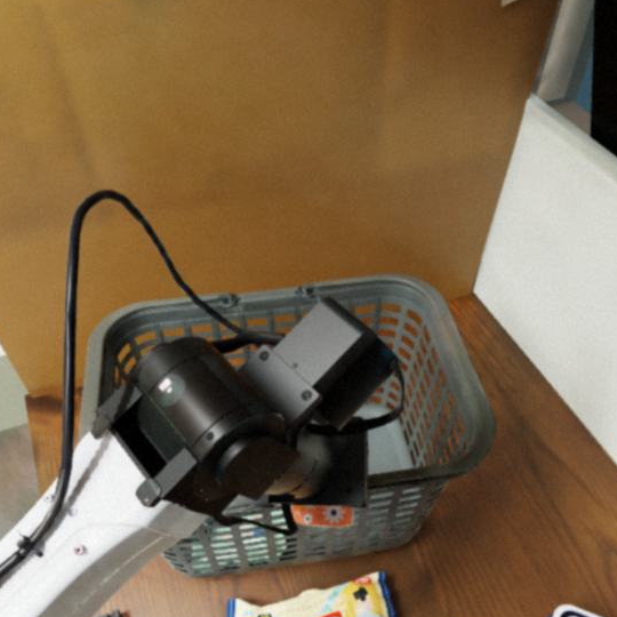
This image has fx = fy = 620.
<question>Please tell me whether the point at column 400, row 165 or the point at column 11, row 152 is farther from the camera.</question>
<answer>Of the point at column 400, row 165 and the point at column 11, row 152, the one with the larger depth is the point at column 400, row 165.</answer>
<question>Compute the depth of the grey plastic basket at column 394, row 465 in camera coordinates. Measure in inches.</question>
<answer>In this image, the depth of the grey plastic basket at column 394, row 465 is roughly 35.3 inches.</answer>
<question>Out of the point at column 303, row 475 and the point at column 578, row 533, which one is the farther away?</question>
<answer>Checking the point at column 303, row 475 against the point at column 578, row 533, the farther from the camera turns out to be the point at column 578, row 533.</answer>
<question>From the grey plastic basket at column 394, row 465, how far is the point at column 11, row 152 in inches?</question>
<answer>Going straight from the grey plastic basket at column 394, row 465 to the point at column 11, row 152 covers 25.5 inches.</answer>
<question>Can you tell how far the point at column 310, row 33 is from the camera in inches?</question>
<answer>The depth of the point at column 310, row 33 is 29.9 inches.</answer>
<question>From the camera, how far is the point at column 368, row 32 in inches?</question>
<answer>Looking through the camera, the point at column 368, row 32 is about 30.7 inches away.</answer>
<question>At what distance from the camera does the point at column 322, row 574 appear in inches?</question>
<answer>From the viewpoint of this photo, the point at column 322, row 574 is 31.9 inches away.</answer>
